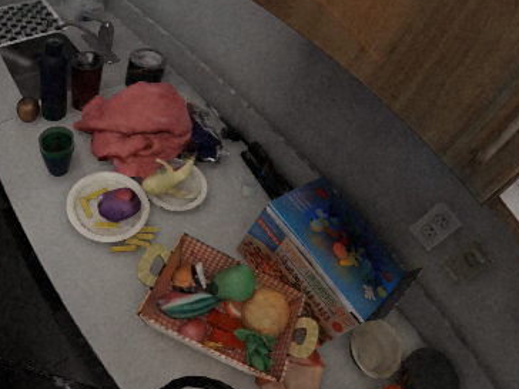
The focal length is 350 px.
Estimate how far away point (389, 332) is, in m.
0.72
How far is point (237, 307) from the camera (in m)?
0.65
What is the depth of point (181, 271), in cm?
64.9
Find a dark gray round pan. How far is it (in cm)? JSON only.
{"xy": [428, 369], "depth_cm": 72.4}
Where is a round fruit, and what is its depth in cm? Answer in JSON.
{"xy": [267, 311], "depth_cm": 58.6}
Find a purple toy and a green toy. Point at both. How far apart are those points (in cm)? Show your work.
Purple toy: at (123, 207), depth ≈ 68.0 cm
Green toy: at (235, 284), depth ≈ 60.0 cm
Offset across the image ≈ 25.6 cm
Depth offset = 68.0 - 60.0 = 8.0 cm
Distance = √(offset across the image² + depth offset²) = √(25.6² + 8.0²) = 26.8 cm
